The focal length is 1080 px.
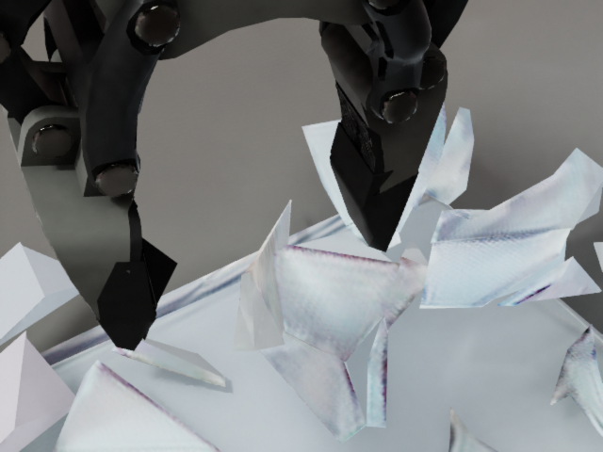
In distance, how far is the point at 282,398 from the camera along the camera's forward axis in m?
0.38

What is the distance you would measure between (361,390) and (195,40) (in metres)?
0.21

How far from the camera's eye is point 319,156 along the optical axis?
0.43 meters

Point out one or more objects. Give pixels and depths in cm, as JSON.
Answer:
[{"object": "folded paper bird", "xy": [460, 267], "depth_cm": 37.6}]

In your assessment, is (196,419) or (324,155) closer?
(196,419)

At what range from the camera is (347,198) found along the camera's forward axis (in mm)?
261

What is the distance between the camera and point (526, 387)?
0.38 metres

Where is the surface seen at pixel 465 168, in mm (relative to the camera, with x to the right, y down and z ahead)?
(64, -23, 422)

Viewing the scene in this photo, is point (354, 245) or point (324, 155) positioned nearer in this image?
point (354, 245)

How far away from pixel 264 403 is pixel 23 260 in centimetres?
9.8

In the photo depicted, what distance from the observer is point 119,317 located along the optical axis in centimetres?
21.7

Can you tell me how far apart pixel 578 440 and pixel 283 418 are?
3.95 inches

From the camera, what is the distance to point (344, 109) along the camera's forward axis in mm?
253

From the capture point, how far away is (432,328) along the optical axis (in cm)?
40.2

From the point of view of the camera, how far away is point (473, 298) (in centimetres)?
36.2

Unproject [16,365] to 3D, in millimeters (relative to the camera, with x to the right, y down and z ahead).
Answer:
(-91, 45, 346)

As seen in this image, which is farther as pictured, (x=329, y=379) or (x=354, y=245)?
(x=354, y=245)
